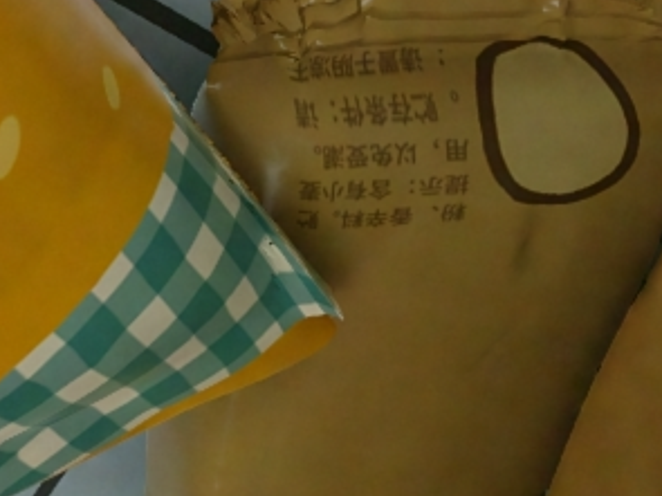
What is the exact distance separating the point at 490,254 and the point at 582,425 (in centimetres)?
2.5

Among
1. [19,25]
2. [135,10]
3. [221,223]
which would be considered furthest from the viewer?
[135,10]

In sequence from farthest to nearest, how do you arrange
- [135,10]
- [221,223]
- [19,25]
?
[135,10] → [221,223] → [19,25]

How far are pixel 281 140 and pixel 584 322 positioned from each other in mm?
49

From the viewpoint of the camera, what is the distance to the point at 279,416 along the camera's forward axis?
15.4 centimetres

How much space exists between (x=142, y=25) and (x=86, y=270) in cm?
5.0

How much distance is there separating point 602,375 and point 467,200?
0.028 m

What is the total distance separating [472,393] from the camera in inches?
6.46

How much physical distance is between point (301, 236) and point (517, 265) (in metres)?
0.028

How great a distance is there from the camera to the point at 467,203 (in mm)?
148

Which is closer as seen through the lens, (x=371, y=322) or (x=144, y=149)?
(x=144, y=149)

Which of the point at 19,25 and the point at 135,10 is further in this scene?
the point at 135,10

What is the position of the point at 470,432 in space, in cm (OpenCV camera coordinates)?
(1.8, 2.3, 16.8)

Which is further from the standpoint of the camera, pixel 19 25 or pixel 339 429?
pixel 339 429

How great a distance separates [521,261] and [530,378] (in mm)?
19

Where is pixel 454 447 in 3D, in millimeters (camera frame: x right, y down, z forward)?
(16, 25, 168)

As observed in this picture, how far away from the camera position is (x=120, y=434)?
0.428 feet

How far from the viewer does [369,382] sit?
155mm

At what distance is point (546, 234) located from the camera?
0.157 metres

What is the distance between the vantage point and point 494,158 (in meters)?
0.149

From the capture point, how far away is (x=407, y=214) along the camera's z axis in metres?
0.146

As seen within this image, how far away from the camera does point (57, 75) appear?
10.2 centimetres

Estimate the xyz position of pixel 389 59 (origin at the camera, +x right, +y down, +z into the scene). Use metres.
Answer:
(0.006, -0.021, 0.149)
